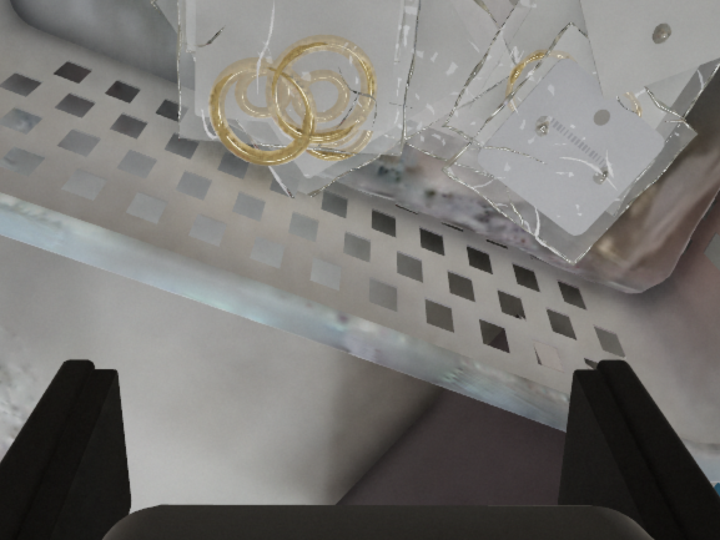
Range to the earring card at (492, 76)? Measure in m. Number only. 0.216
Which way should you move, and how far in each direction, so you point directly at the small earring card at (564, 146)? Measure in m. Number only. Use signs: + is right and up. 0.057, 0.003
What's the fingertip-to-target distance if the target is the white basket at (686, 347)? Measure in m. Number only. 0.148
Side of the earring card at (492, 76) with respect to the end effector: left or right? right
Measure how far pixel (105, 21) is from the gripper's fingertips. Measure in m. Number only. 0.159
Advance the TCP 0.23 meters along its approach direction: would it remain short of the small earring card at (564, 146)? Reply YES or NO. NO
Is pixel (361, 316) at a distance of less than 0.03 meters from the tips of the gripper fingers? Reply YES or NO. NO
